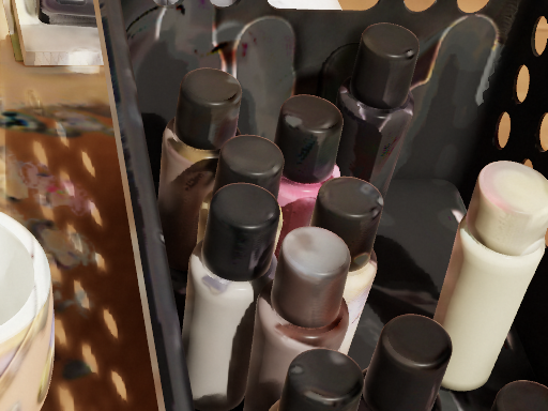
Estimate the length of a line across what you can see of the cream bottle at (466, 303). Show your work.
True size ≈ 2.7 cm
Opposite edges: (440, 295), (513, 318)
Size in the image = √((513 − 440)² + (318 − 295)²) = 77 px
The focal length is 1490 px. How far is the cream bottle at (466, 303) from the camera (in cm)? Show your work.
Depth = focal length × true size ÷ size in the image = 1490 × 2.7 ÷ 77 = 52.2 cm
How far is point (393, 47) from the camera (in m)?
0.563
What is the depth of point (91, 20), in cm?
67.6
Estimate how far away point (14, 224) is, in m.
0.479
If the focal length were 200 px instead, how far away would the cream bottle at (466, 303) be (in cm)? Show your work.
Depth = focal length × true size ÷ size in the image = 200 × 2.7 ÷ 77 = 7.0 cm
